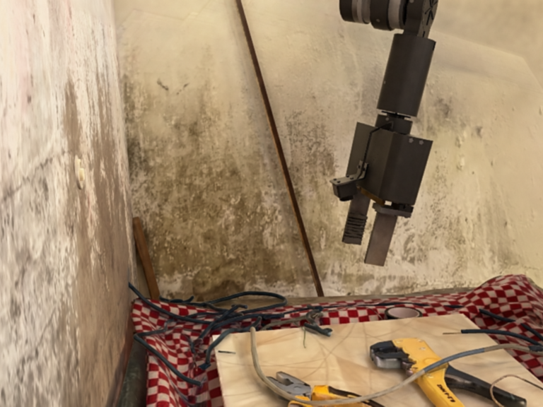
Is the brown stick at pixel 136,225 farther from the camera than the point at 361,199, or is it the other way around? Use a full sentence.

Of the brown stick at pixel 136,225 and the point at 361,199, the one farther from the camera is the brown stick at pixel 136,225.

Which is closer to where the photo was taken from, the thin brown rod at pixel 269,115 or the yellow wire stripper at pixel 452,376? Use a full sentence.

Looking at the thin brown rod at pixel 269,115 and the yellow wire stripper at pixel 452,376, the camera sits closer to the yellow wire stripper.

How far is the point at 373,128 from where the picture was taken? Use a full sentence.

Measured from the camera, the point at 373,128 is 29.4 in away.

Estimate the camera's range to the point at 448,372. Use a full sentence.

The z-distance from the camera to the point at 448,372 is 25.7 in.

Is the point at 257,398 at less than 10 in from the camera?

Nope.

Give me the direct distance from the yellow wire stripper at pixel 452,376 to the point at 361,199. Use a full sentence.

Between the yellow wire stripper at pixel 452,376 and the point at 361,199, the distance is 9.9 in.

